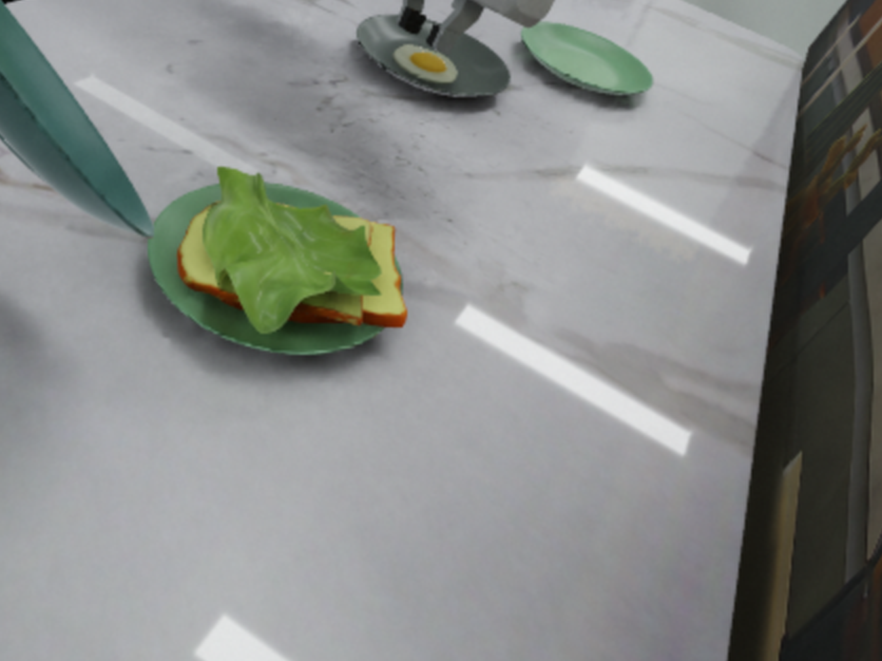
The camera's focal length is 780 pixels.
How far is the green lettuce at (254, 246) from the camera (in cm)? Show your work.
Real size ≈ 9.1 cm
Opposite edges: (211, 261), (333, 219)
Size in the image = √((333 - 211)² + (261 - 219)²) = 129 px
Distance = focal length · real size / size in the image = 780 · 9.1 / 129 = 55.0 cm
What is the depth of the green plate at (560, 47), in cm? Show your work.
Real size ≈ 17.6 cm
Opposite edges: (521, 33), (651, 86)
Size in the image = √((651 - 521)² + (86 - 33)²) = 140 px
Distance = focal length · real size / size in the image = 780 · 17.6 / 140 = 98.1 cm
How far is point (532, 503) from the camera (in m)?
0.475
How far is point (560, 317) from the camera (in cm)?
61.8
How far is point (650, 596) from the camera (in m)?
0.449
